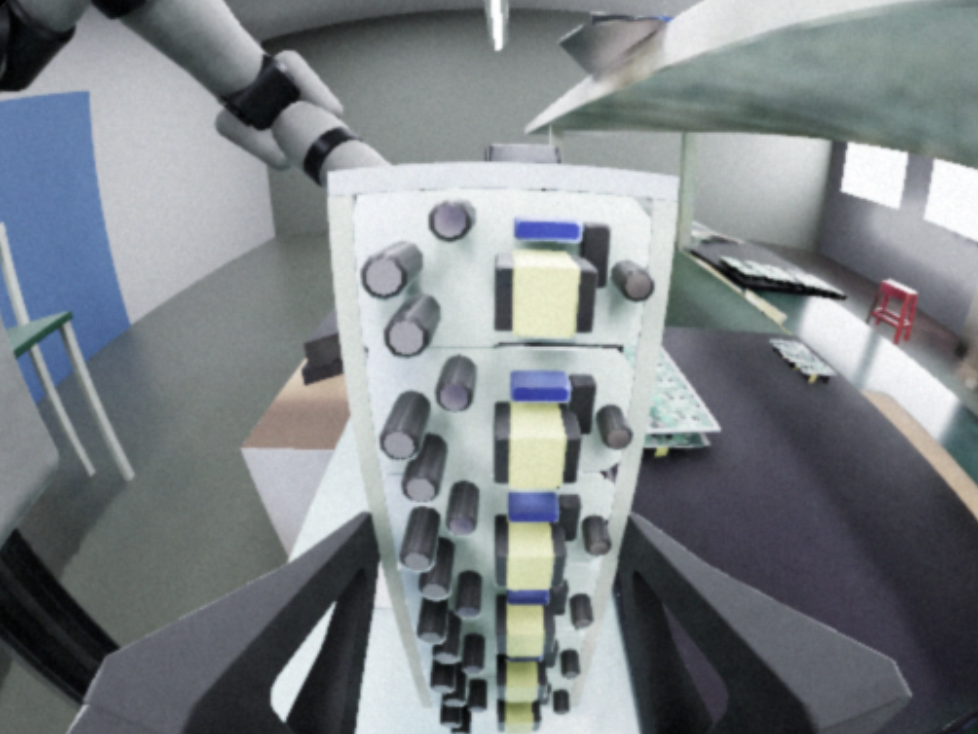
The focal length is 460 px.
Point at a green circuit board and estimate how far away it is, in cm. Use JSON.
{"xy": [694, 417], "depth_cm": 34.9}
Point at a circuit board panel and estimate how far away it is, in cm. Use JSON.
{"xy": [505, 456], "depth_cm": 8.3}
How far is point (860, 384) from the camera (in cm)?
60.5
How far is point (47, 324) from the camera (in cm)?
94.8
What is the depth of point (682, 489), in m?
0.327
